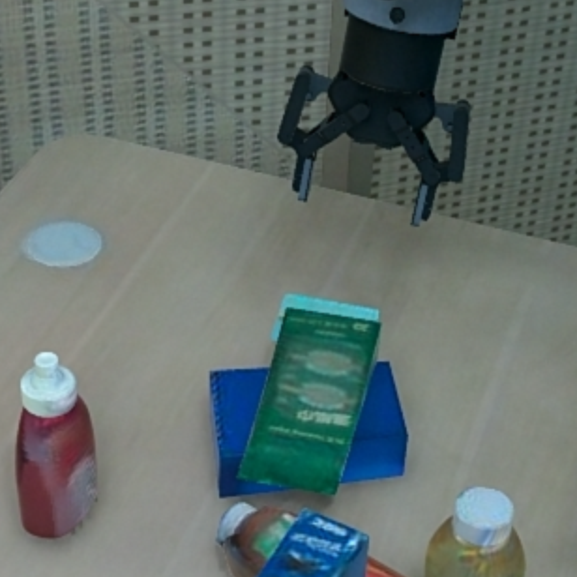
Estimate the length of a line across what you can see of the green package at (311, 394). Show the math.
Physical size ≈ 7.9 cm
Opposite edges: (266, 383), (361, 407)
Apparent size = √((361 - 266)² + (407 - 383)²) = 98 px
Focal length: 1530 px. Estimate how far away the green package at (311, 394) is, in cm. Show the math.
Depth = focal length × physical size / apparent size = 1530 × 7.9 / 98 = 123.3 cm
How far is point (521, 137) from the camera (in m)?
2.043
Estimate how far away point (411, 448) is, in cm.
130.7
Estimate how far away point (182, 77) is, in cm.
181.2
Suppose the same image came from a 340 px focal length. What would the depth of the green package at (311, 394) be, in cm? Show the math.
Depth = focal length × physical size / apparent size = 340 × 7.9 / 98 = 27.4 cm
